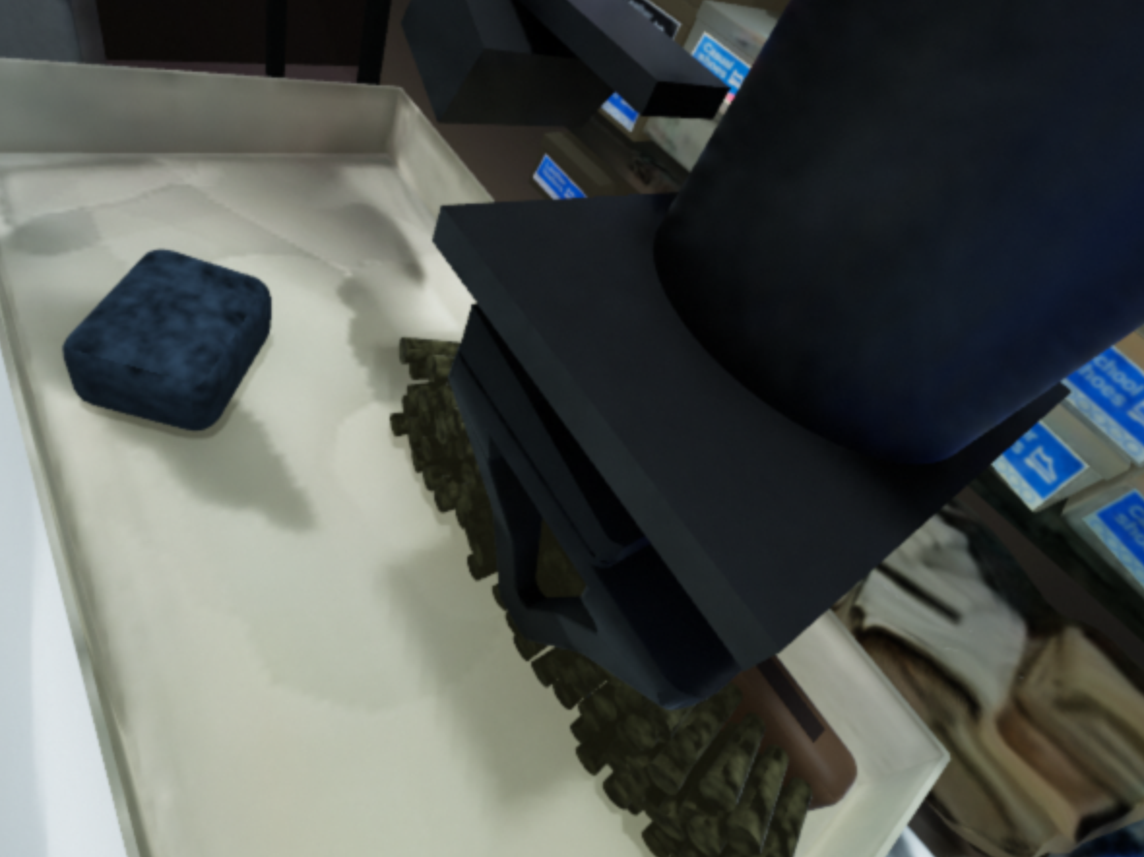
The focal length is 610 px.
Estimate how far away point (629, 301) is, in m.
0.081
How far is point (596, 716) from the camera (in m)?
0.144
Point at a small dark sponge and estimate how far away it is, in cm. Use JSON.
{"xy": [192, 336], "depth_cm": 16.4}
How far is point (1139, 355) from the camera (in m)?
0.639
